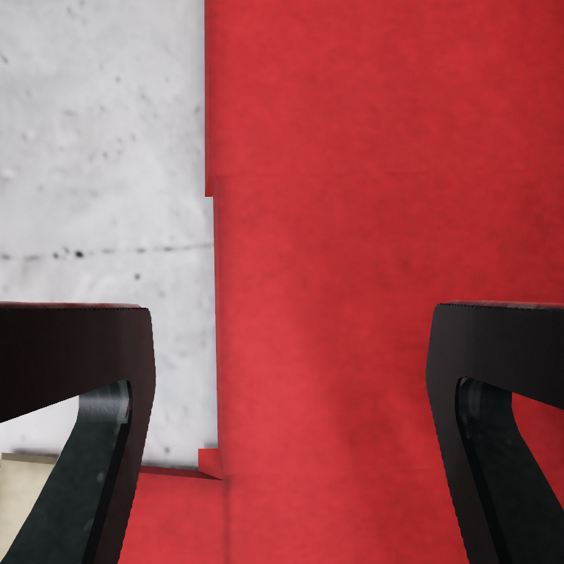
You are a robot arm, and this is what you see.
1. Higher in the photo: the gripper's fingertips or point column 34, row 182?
point column 34, row 182
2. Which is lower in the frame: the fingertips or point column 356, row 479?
point column 356, row 479
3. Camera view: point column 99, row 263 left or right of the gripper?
left
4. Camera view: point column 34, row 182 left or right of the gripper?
left
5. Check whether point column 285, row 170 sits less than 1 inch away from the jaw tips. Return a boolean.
false
